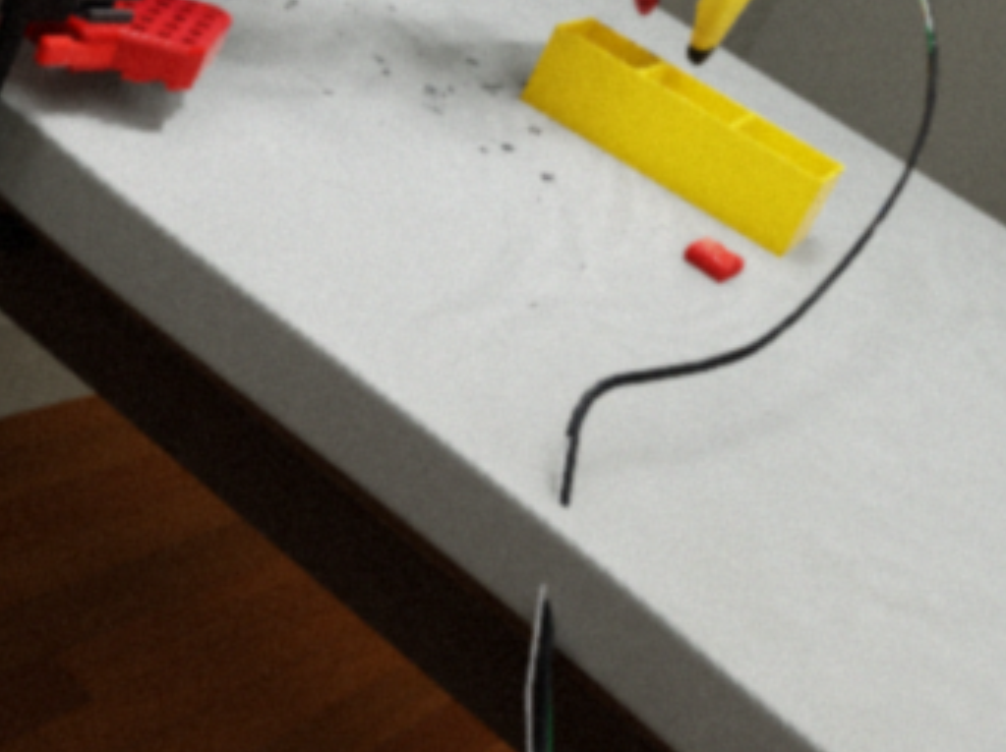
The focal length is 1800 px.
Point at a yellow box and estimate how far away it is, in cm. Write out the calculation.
Position in the image: (718, 175)
Edges: (543, 50), (817, 215)
Size in the image = √((817 − 543)² + (215 − 50)²) = 320 px
Physical size ≈ 14.6 cm
Distance from the camera = focal length × physical size / size in the image = 1800 × 14.6 / 320 = 82.1 cm
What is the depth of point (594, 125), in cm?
83.0
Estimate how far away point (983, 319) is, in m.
0.872
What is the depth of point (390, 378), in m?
0.531
